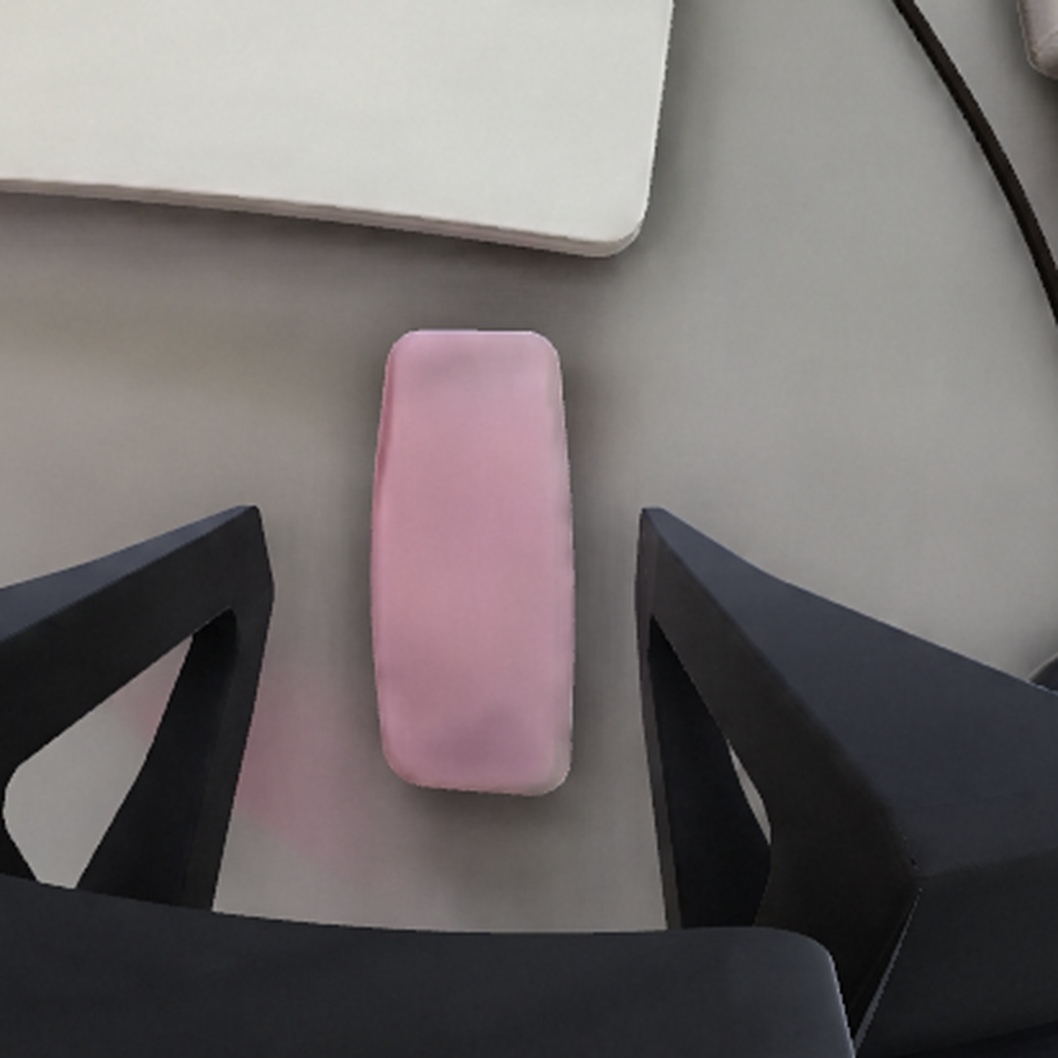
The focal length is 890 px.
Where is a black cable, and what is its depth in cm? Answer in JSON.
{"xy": [992, 157], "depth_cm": 12.8}
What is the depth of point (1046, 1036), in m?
0.04
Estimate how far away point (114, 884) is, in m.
0.08
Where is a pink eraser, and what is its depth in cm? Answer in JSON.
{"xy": [466, 491], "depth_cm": 11.1}
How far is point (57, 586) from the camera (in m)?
0.07
